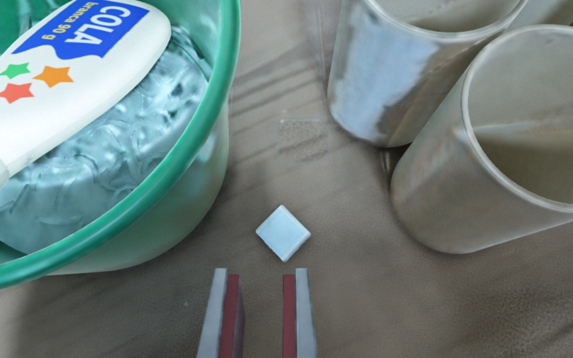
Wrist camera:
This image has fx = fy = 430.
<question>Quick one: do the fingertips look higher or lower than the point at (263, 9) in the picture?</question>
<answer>lower</answer>
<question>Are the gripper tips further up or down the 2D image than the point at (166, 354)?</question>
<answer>up</answer>
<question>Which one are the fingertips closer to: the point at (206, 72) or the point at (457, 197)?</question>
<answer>point at (457, 197)</answer>
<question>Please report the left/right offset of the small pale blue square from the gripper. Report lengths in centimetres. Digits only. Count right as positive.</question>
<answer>0.1</answer>
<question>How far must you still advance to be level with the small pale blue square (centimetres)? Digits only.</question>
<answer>7.0</answer>
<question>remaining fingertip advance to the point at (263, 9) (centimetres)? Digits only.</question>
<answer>18.8</answer>
